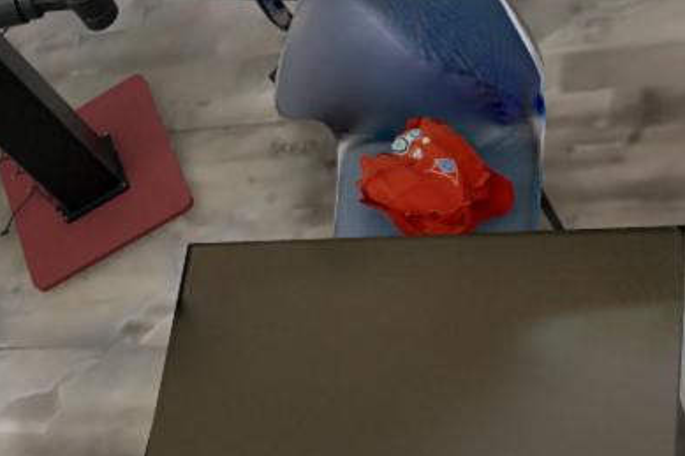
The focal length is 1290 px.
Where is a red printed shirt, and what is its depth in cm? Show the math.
Position in the image: (428, 189)
Edges: (395, 227), (469, 144)
Apparent size = sqrt((469 - 395)^2 + (227 - 144)^2) = 111 px
Physical size: about 20.9 cm
Depth = focal length * physical size / apparent size = 1290 * 20.9 / 111 = 242.9 cm
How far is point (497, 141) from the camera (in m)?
2.38
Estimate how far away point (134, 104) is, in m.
3.37
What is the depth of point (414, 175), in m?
2.29
